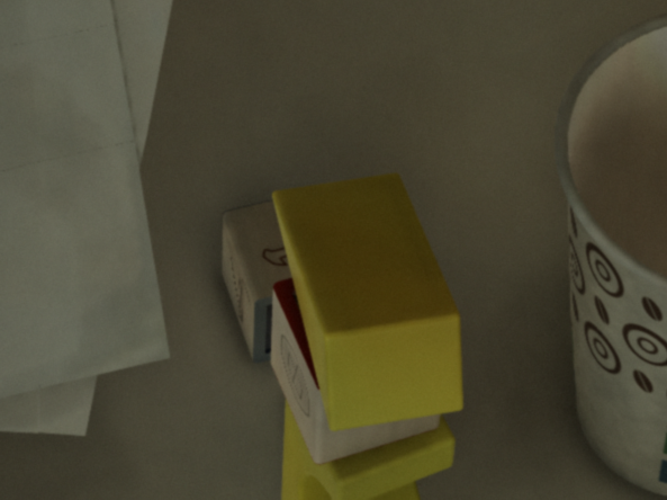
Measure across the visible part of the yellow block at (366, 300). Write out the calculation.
Real span ≈ 3.2 cm
Opposite edges: (301, 317), (445, 281)
Apparent span = √((445 − 301)² + (317 − 281)²) = 148 px
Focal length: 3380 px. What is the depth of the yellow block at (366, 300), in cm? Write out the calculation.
Distance from the camera = focal length × real span / apparent span = 3380 × 3.2 / 148 = 73.1 cm
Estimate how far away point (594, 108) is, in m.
0.837
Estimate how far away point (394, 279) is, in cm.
71.8
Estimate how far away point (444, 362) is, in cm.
71.1
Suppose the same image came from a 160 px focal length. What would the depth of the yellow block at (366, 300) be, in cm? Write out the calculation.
Distance from the camera = focal length × real span / apparent span = 160 × 3.2 / 148 = 3.5 cm
